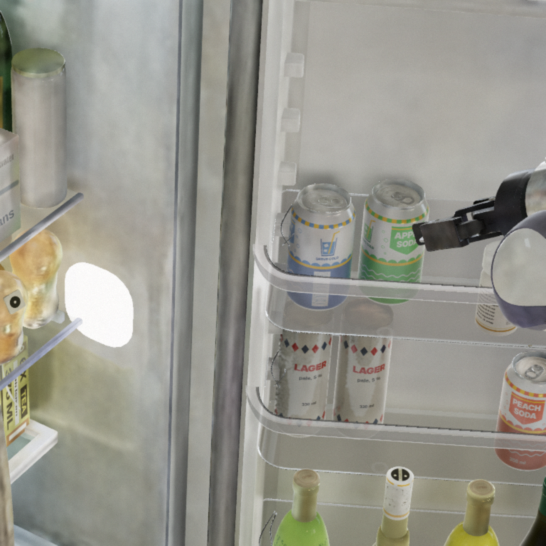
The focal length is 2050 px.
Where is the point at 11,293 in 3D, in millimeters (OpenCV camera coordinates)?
(-272, 21, 2127)

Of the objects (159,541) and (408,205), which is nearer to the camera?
(408,205)

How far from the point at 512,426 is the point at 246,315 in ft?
0.997

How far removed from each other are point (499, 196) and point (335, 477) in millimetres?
561

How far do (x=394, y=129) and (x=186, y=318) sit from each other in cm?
34.1

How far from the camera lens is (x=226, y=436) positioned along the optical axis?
7.334 ft

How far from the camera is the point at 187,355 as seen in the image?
7.451 feet

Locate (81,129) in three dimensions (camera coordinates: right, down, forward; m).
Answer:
(-0.201, -0.151, 2.143)

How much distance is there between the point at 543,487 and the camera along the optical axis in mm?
2143

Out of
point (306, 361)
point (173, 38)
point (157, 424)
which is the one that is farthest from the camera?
point (157, 424)

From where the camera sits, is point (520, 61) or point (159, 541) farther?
point (159, 541)

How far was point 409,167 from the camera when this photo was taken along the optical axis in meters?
2.086

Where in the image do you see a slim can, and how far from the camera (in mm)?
(29, 105), 2074 mm

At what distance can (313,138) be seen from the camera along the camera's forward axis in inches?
81.53

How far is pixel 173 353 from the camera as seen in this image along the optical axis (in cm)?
223.6

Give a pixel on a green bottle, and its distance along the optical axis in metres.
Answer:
[301,517], 2.166 metres

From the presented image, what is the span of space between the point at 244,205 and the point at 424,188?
0.189 meters

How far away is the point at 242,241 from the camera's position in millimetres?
2087

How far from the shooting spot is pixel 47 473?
2.454 m

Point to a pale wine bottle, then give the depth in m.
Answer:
[392, 528], 2.171 m

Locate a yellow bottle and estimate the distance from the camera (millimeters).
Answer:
[480,501], 2143 millimeters
